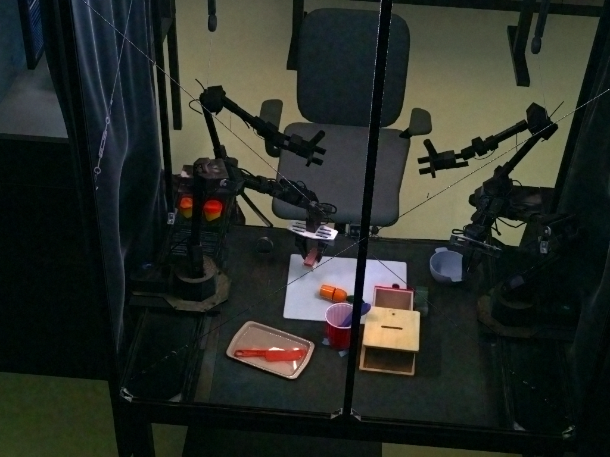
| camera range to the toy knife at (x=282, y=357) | 2.57 meters |
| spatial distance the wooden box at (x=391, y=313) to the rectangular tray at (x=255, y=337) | 0.40 meters |
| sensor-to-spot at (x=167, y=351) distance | 2.59 meters |
